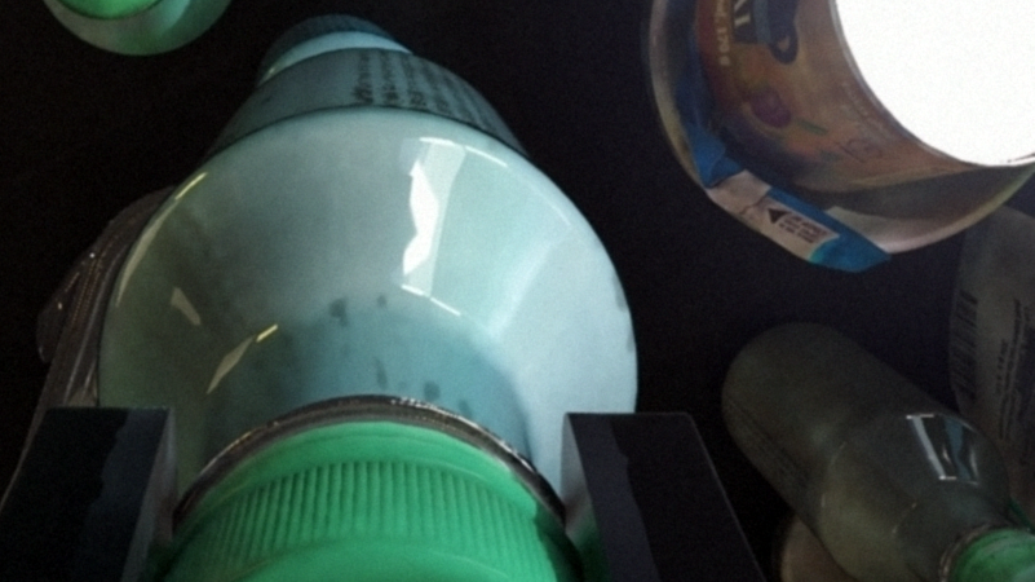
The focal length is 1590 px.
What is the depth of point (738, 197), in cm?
39.0
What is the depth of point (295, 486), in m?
0.081
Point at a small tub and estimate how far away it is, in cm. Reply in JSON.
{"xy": [812, 78], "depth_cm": 37.7}
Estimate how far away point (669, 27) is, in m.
0.436
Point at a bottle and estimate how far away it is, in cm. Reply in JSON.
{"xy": [848, 475], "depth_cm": 38.8}
